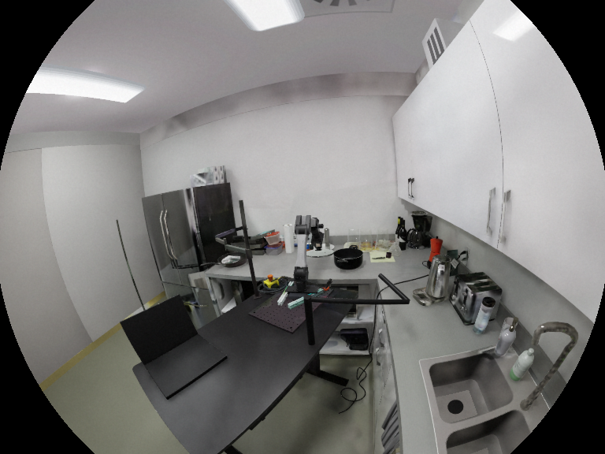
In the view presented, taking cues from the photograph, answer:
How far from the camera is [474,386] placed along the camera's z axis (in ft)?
1.788

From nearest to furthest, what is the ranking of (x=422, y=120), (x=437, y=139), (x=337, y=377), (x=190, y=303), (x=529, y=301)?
(x=529, y=301), (x=437, y=139), (x=422, y=120), (x=337, y=377), (x=190, y=303)

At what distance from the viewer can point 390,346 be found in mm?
810

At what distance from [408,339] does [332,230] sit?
1.502m

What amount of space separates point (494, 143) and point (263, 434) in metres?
2.044

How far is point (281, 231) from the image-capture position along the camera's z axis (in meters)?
2.337

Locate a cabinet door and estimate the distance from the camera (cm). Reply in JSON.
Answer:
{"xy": [468, 143], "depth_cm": 60.6}

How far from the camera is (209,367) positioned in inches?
26.93

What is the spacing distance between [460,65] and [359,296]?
1.949 meters

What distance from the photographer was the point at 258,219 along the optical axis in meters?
2.360

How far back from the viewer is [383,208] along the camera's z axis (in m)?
2.046

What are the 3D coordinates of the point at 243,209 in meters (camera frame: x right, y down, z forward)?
(-0.330, -0.098, 1.142)

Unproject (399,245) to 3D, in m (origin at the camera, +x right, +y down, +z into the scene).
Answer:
(0.928, 0.178, 1.890)

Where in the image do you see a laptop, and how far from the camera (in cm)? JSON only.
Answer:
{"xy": [195, 358], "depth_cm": 72.5}

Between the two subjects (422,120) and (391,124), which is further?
(391,124)

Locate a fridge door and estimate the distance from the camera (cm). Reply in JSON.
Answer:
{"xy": [176, 218], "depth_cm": 173.0}

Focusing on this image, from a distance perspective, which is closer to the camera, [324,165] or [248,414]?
[248,414]

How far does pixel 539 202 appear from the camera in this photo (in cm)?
28.3

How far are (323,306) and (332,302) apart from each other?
1.282ft

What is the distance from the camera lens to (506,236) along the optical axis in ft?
1.414
